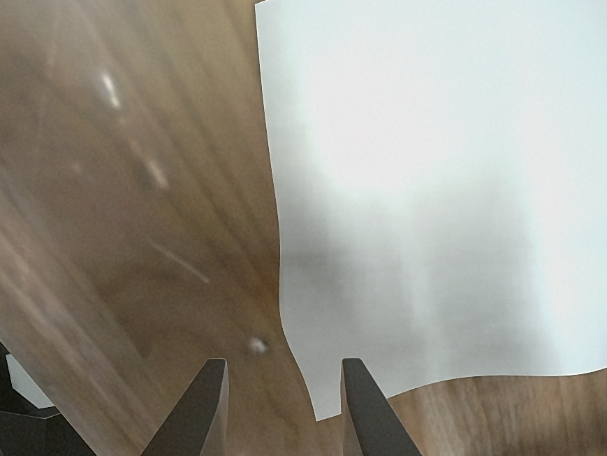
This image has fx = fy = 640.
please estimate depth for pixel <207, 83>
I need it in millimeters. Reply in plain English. Along the camera's viewing axis, pixel <207, 83> is 162 mm out.
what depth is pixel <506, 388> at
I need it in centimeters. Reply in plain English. In this image, the depth of pixel <506, 388> is roughly 25.1 cm.
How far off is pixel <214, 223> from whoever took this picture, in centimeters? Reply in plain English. The distance from the camera to pixel <214, 223> is 18.1 cm.
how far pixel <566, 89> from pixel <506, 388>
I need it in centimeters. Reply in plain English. A straight line from pixel <566, 89> to pixel <506, 388> would be 12.0 cm long.
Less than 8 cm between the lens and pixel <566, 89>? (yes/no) no
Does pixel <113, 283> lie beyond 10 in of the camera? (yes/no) no
